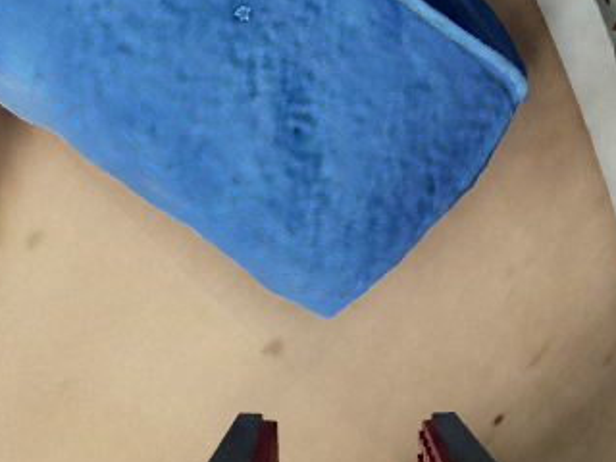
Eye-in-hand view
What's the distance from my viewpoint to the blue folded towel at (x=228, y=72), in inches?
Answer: I'd say 5.1 in.
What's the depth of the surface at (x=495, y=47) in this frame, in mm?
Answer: Estimated at 157 mm.
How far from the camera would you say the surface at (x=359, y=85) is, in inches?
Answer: That's 5.4 in.
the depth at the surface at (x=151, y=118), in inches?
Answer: Close to 5.2 in.
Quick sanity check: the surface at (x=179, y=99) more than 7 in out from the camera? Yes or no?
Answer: No
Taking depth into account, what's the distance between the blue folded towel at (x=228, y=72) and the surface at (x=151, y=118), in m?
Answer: Just about 0.020 m.
